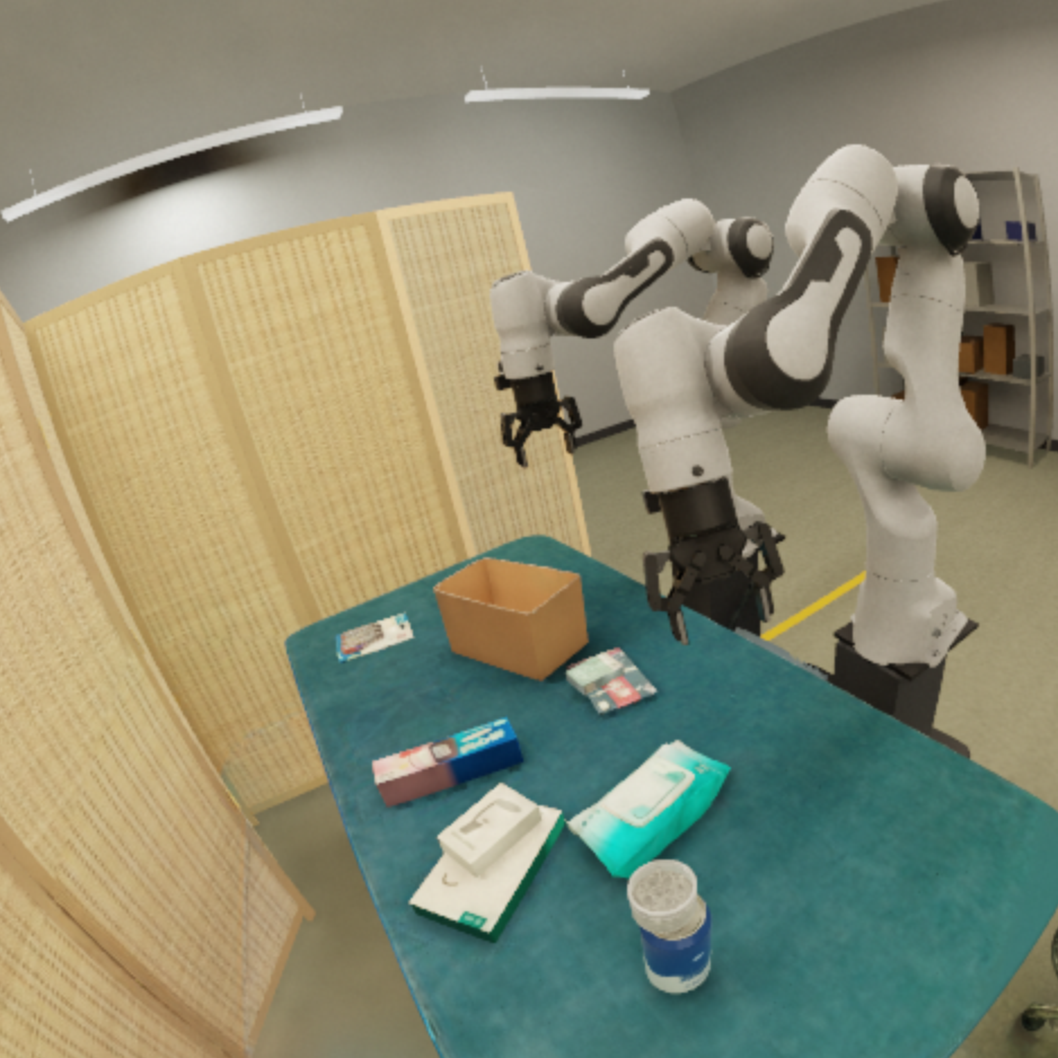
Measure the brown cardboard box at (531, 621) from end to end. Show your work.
Actual size ≈ 26.3 cm
Endpoints: (440, 607), (586, 630)
Size in the image = √((586 - 440)² + (630 - 607)²) = 148 px
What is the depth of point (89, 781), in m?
0.894
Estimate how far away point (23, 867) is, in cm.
69.8
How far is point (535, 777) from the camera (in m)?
0.821
